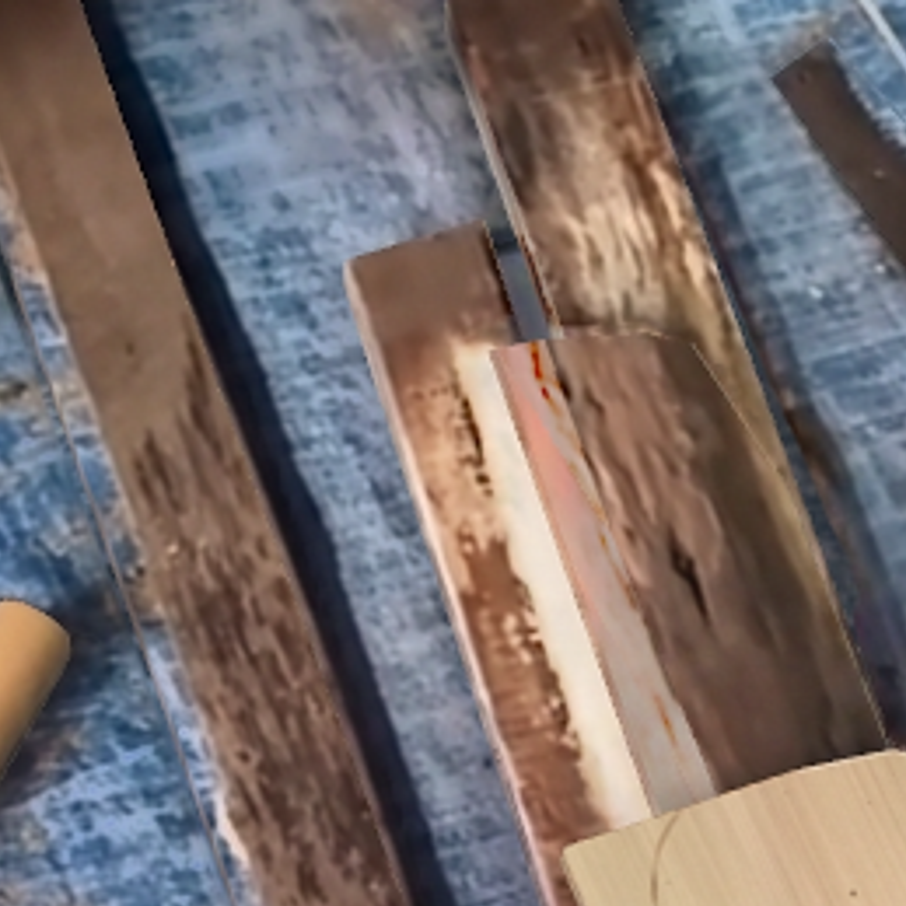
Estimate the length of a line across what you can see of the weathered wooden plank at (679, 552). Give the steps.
Physical span ≈ 8.2 cm
Edge pixels: (573, 591), (797, 510)
Span in pixels = √((797 - 573)² + (591 - 510)²) = 238 px
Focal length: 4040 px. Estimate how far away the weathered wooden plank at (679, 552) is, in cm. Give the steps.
Depth = focal length · physical span / span in pixels = 4040 · 8.2 / 238 = 139.2 cm
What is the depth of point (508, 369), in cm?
138.7
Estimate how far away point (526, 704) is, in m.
1.36
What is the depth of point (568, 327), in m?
1.42
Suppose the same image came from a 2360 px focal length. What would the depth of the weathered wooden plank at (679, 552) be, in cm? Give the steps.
Depth = focal length · physical span / span in pixels = 2360 · 8.2 / 238 = 81.3 cm
